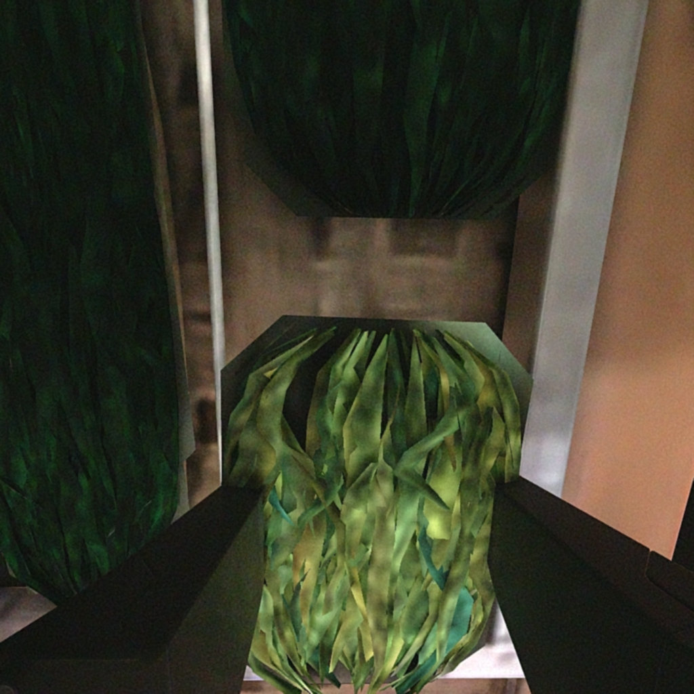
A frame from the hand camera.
the light green seaweed handful near (449, 404) z-depth: 9 centimetres
point (238, 11) z-depth: 10 centimetres
point (618, 59) z-depth: 10 centimetres
point (347, 59) z-depth: 10 centimetres
